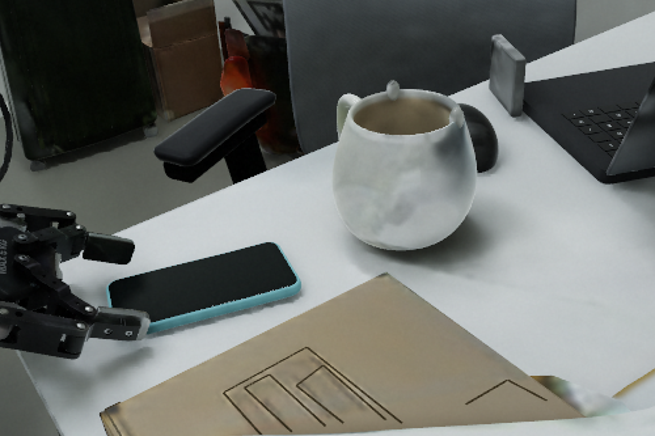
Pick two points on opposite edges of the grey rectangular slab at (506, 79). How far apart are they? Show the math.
Physical size ≈ 6.7 cm
Edges: (504, 108), (509, 42)
Size in pixels = √((509 − 504)² + (108 − 42)²) = 66 px
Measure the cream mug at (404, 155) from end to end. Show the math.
Physical size ≈ 13.4 cm
Edges: (404, 89), (404, 250)
Size in pixels = 250 − 89 = 161 px
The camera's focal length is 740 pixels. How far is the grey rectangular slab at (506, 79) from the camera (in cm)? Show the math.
Distance = focal length × physical size / size in pixels = 740 × 6.7 / 66 = 75.1 cm
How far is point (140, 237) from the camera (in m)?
0.650
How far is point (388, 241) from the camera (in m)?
0.572
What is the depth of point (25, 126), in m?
2.360
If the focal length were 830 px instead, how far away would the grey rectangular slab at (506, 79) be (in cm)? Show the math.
Distance = focal length × physical size / size in pixels = 830 × 6.7 / 66 = 84.3 cm
